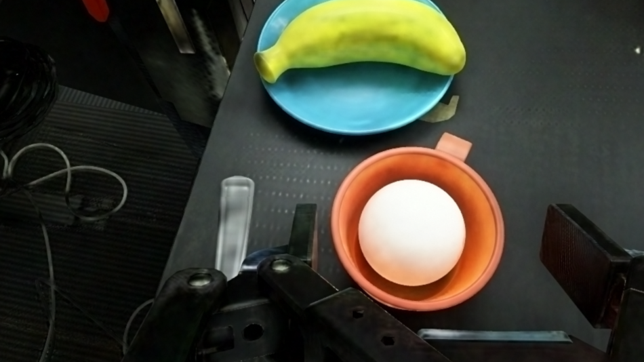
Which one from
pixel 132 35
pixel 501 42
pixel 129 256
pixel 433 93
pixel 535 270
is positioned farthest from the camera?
pixel 129 256

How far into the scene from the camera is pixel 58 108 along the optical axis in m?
1.157

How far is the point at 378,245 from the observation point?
6.46 inches

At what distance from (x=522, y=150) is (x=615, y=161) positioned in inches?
1.62

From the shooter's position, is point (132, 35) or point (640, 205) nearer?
point (640, 205)

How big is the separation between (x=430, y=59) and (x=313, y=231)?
115 millimetres

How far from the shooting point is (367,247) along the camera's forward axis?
170mm

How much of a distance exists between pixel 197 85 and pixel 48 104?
22.6cm

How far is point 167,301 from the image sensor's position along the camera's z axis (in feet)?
0.332

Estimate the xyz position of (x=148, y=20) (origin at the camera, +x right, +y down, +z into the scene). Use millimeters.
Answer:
(-219, -203, 593)

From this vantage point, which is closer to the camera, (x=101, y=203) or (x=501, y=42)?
(x=501, y=42)

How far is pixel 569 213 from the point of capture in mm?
146

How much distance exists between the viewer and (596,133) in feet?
0.715

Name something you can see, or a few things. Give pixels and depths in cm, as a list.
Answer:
- white ball (415,222): 15.9 cm
- yellow banana (388,28): 21.0 cm

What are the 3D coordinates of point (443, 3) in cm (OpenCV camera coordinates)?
(6.6, -9.8, 25.6)

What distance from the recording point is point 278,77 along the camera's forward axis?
0.231 metres

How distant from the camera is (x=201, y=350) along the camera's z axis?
0.111 meters

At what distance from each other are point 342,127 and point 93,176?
1010 mm
